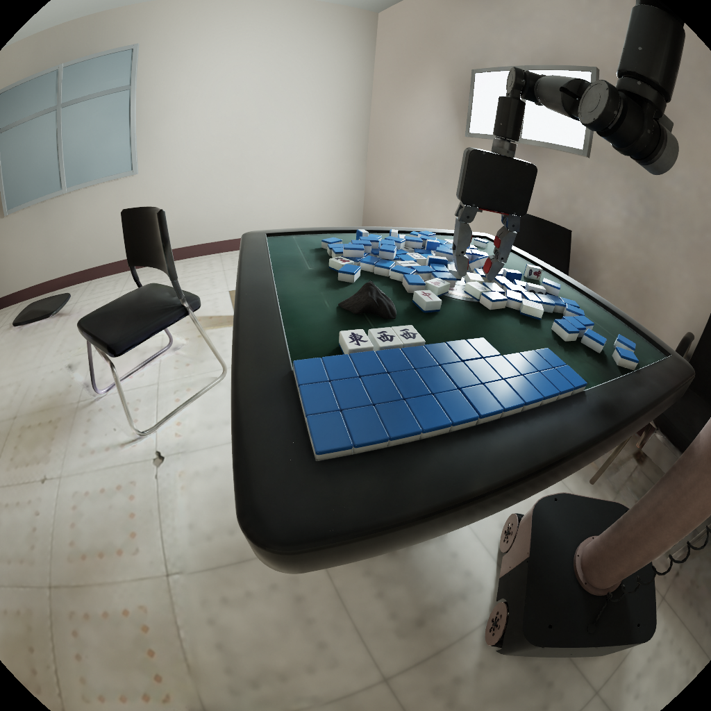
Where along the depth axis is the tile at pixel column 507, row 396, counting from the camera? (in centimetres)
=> 34.3 cm.
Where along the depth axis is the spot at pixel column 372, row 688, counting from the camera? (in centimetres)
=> 52.9 cm.
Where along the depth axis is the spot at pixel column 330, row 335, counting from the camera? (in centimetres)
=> 46.4 cm.
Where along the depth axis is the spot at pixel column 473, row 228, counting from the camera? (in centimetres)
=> 221.0 cm.
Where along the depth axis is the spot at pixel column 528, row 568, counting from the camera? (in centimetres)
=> 62.0 cm.
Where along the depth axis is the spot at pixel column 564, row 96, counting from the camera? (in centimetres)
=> 26.7 cm.
